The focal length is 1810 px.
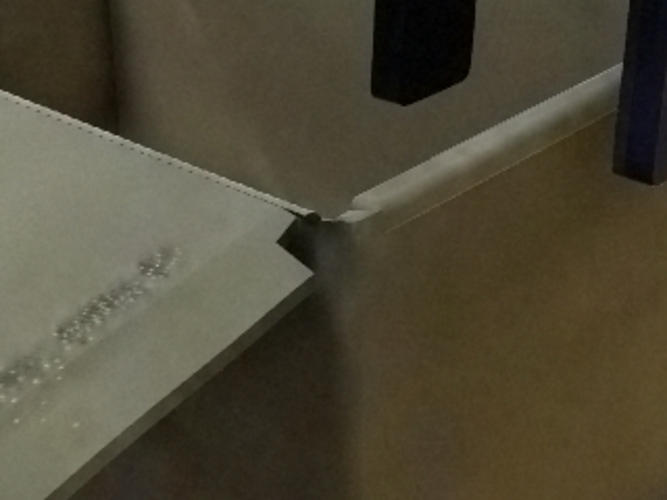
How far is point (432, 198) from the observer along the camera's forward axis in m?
0.279

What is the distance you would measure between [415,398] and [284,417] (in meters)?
0.022

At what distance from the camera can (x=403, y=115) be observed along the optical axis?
0.466 meters

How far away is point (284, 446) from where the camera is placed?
29.2cm

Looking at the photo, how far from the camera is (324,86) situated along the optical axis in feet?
1.578

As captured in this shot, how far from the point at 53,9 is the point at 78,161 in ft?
0.758

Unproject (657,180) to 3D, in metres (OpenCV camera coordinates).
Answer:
(0.052, -0.011, 0.288)

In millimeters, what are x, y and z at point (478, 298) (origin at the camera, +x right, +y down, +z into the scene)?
(24, 8, 299)

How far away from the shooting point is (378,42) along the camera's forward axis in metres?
0.314

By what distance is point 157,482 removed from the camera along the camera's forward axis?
0.318 metres

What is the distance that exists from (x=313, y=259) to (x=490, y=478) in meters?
0.067

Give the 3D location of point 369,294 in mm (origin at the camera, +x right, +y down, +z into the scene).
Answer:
(6, 7, 274)

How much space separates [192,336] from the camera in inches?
9.80

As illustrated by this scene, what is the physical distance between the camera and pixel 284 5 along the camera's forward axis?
1.576 ft

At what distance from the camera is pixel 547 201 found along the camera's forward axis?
30.7 centimetres
